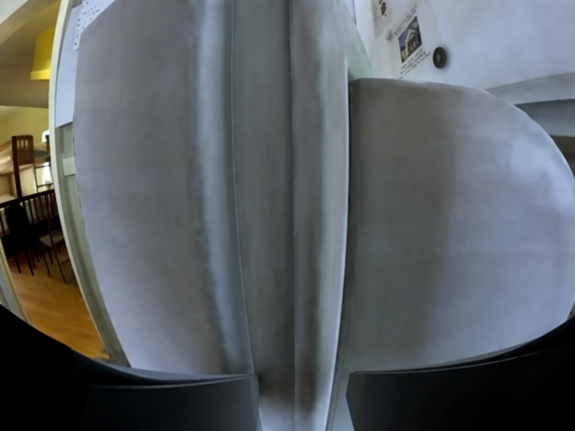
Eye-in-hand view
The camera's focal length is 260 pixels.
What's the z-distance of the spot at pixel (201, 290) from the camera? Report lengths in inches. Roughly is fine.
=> That's 2 in.
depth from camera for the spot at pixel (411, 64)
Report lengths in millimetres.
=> Somewhere near 332 mm.
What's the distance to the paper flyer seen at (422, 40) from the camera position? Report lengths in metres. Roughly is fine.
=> Somewhere near 0.28 m.
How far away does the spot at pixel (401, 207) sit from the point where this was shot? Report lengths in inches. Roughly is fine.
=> 3 in.
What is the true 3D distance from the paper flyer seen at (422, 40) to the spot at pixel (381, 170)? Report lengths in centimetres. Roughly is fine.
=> ~35 cm
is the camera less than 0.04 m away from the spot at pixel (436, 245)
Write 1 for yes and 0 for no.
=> 0
